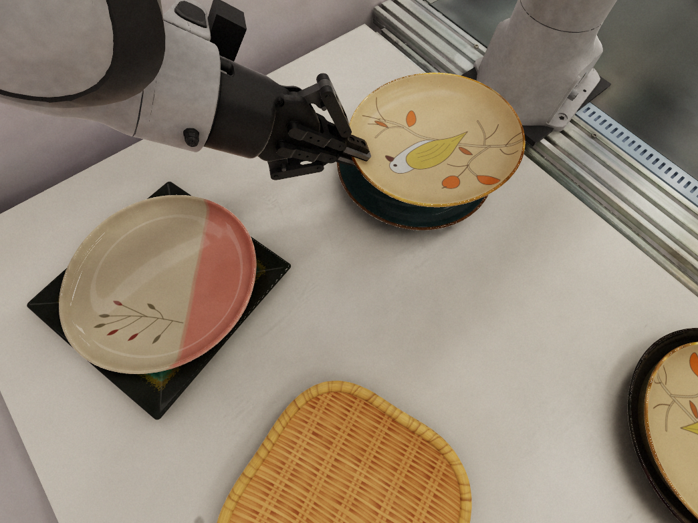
Prompt: The cream bird plate located at (430, 119) is how far from the camera?
Response: About 428 millimeters.

Prompt: Distance between the cream bird plate located at (430, 119) and pixel (670, 149) please
Response: About 404 millimeters.

Prompt: For this photo, is pixel (596, 266) or pixel (41, 29) closer to the camera?
Response: Pixel (41, 29).

